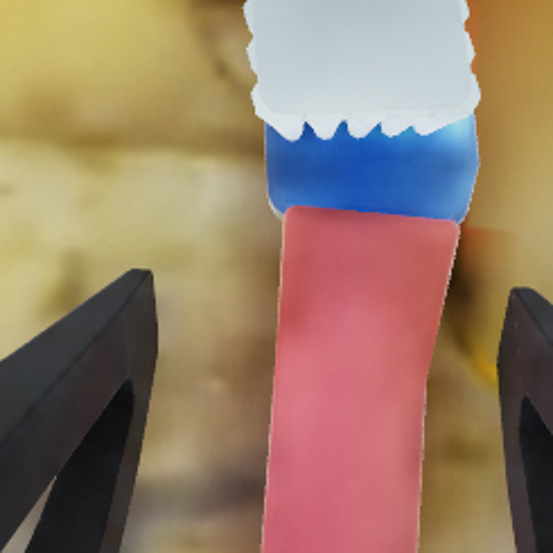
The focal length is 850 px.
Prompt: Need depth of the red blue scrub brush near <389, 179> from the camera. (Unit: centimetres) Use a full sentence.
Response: Along the camera's viewing axis, the red blue scrub brush near <389, 179> is 11.6 cm out.

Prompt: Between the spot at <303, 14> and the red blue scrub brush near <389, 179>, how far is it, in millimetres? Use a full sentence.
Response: The 3D distance between the red blue scrub brush near <389, 179> and the spot at <303, 14> comes to 28 mm.

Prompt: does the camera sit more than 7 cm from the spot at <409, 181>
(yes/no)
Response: Yes.

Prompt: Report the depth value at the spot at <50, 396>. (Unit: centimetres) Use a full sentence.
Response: The spot at <50, 396> is at a depth of 8.0 cm.

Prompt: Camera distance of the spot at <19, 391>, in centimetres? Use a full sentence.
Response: In this image, the depth of the spot at <19, 391> is roughly 7.9 cm.

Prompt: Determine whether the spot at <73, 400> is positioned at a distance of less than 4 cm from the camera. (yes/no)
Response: No.

